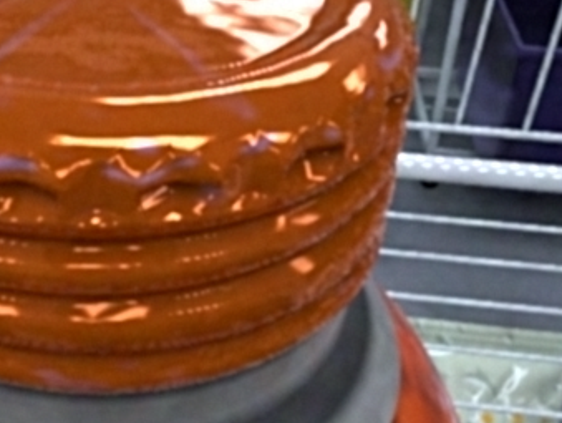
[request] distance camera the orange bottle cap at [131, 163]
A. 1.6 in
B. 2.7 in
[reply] A. 1.6 in
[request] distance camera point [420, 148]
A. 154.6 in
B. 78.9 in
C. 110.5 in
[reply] B. 78.9 in
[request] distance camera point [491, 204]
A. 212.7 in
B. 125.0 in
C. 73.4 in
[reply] C. 73.4 in
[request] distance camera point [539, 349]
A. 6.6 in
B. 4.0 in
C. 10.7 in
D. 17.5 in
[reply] D. 17.5 in
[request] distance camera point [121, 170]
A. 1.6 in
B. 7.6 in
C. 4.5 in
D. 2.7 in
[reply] A. 1.6 in
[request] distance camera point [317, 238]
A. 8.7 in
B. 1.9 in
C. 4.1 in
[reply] B. 1.9 in
